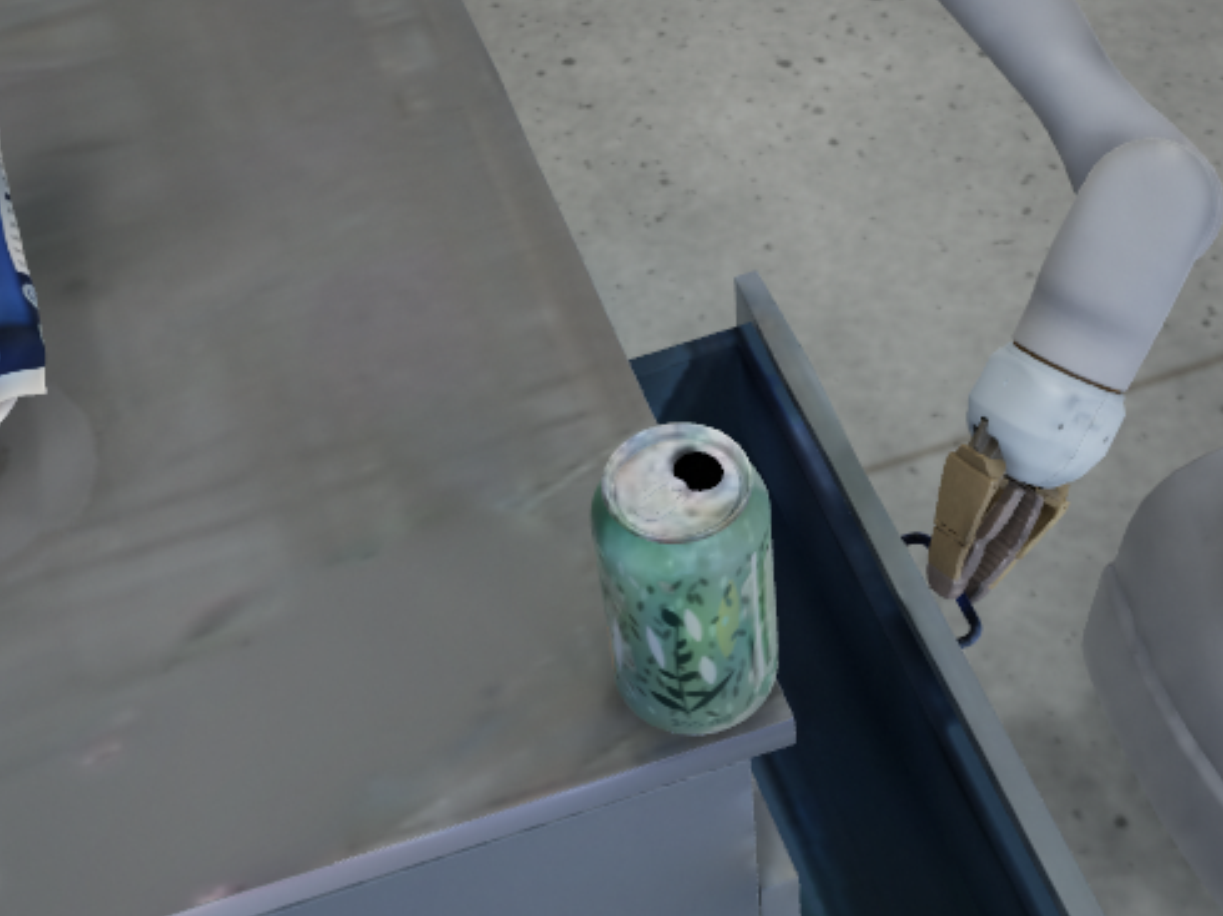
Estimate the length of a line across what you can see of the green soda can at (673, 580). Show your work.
Real span ≈ 6.4 cm
Edges: (601, 591), (773, 566)
Span in pixels = √((773 - 601)² + (591 - 566)²) = 174 px
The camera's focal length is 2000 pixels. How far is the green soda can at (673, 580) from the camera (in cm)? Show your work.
Distance from the camera = focal length · real span / span in pixels = 2000 · 6.4 / 174 = 73.6 cm
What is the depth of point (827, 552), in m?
1.382
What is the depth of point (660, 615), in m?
0.731
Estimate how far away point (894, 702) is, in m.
1.328
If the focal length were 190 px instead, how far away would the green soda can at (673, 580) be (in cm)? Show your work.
Distance from the camera = focal length · real span / span in pixels = 190 · 6.4 / 174 = 7.0 cm
